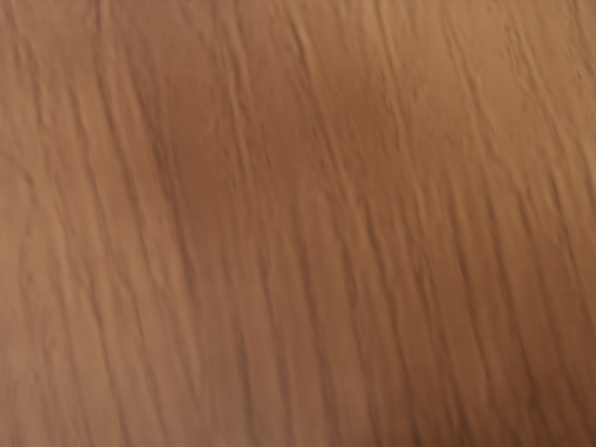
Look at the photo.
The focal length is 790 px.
Report the depth value at the point at [511, 352]. Give it in metres. Leave out the unit.
Answer: 0.115
What depth would a depth sensor at the camera report for the point at [460, 318]? Give it in metres. Leave out the unit.
Answer: 0.116
Camera-to-point at [154, 164] range? Give it in metres. Leave out the unit.
Answer: 0.123
How far is the point at [567, 336] from the point at [154, 164]? Give it in metres. Leave out the unit.
Answer: 0.067
depth from camera for the point at [567, 336]
Give it in metres. Leave out the unit.
Answer: 0.115
